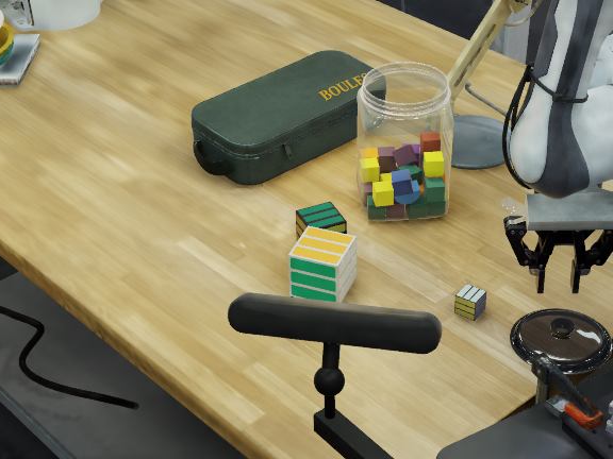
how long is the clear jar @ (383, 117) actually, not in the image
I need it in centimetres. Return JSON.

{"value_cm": 22}

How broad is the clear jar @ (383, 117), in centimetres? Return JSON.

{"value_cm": 14}

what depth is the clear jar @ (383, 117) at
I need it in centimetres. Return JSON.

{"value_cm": 178}

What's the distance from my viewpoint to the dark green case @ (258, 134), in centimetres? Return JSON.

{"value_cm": 195}

